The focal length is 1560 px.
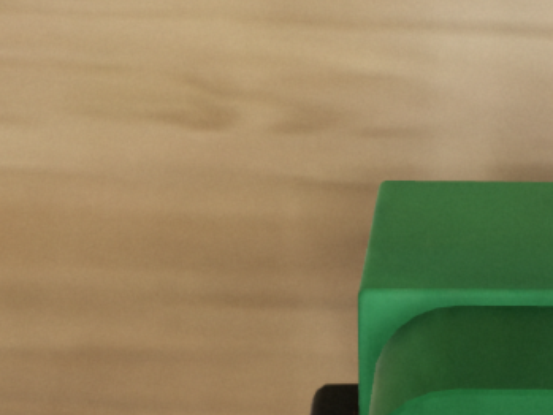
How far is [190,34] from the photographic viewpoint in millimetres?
222

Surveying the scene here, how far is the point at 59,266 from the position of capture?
0.23m

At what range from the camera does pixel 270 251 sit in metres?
0.23

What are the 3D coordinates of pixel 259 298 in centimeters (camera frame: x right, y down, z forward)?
(-0.2, 1.3, 23.2)

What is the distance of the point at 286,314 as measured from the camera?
0.764 feet

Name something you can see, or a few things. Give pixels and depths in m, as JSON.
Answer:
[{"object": "green block", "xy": [465, 393], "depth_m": 0.135}]

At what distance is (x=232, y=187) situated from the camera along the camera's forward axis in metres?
0.23

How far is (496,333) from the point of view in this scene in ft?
0.48

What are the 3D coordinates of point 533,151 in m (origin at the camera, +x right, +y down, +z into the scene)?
(0.037, -0.008, 0.221)

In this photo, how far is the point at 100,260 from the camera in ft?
0.77

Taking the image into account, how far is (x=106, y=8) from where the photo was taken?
22.2cm
